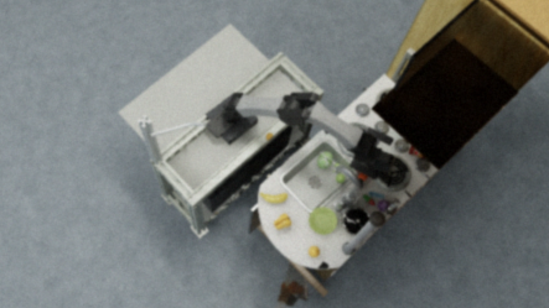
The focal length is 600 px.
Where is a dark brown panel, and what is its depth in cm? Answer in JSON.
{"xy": [429, 47], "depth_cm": 162.7}
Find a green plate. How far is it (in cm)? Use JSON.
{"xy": [329, 222], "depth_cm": 208.0}
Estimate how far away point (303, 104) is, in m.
1.890
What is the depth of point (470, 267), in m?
2.585
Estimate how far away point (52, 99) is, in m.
2.870
